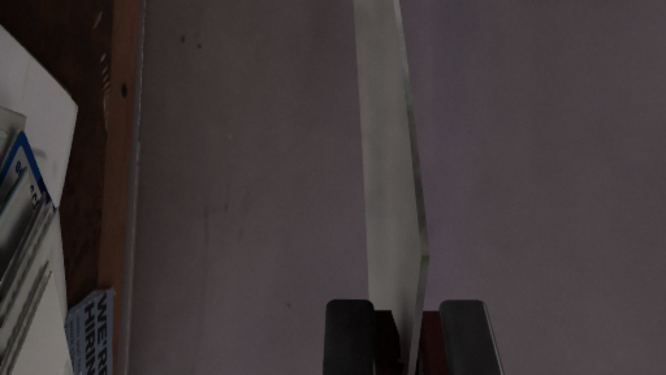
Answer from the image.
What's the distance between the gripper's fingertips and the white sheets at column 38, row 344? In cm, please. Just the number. 23.2
